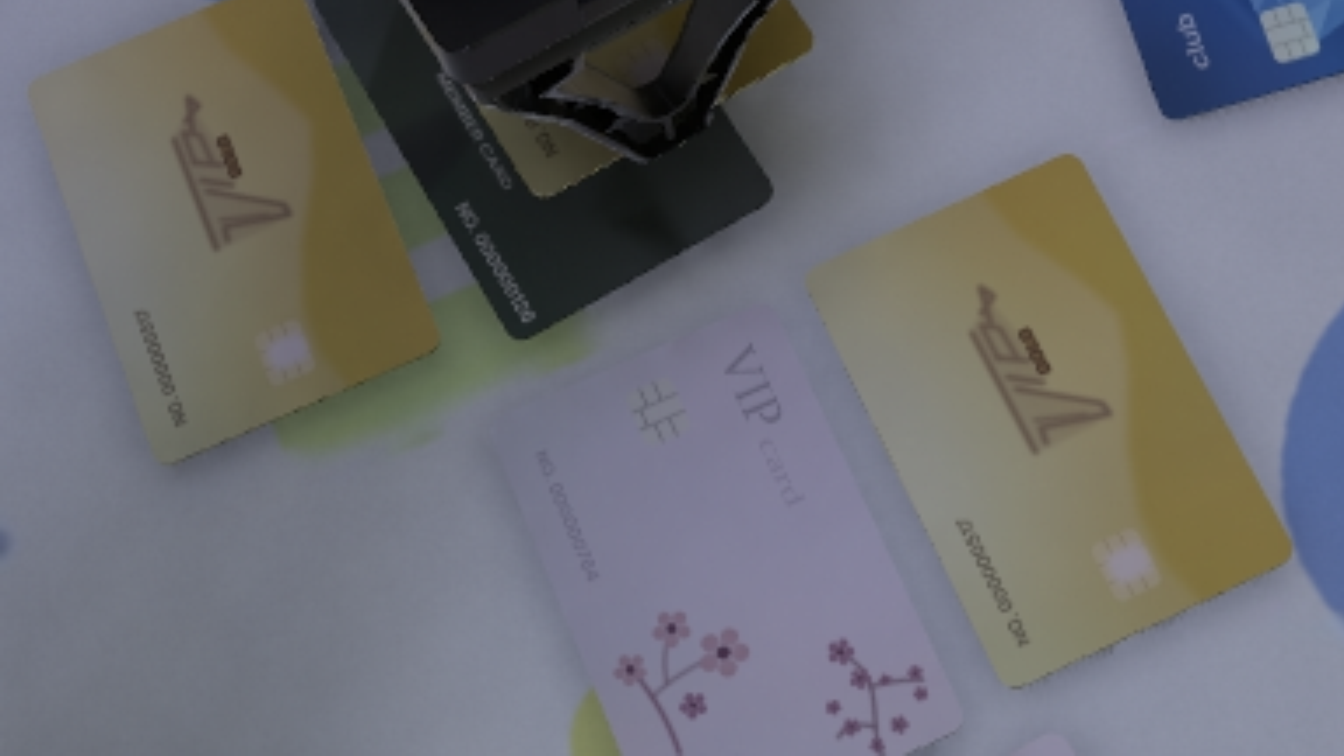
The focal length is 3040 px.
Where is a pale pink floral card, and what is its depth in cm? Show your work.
Pixel: (810, 621)
Opposite edges: (574, 642), (870, 512)
Size in the image = √((870 − 574)² + (642 − 512)²) = 323 px
Actual size ≈ 5.5 cm
Depth = focal length × actual size ÷ size in the image = 3040 × 5.5 ÷ 323 = 51.8 cm
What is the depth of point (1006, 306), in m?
0.532
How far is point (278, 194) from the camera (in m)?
0.555
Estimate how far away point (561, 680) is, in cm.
51.3
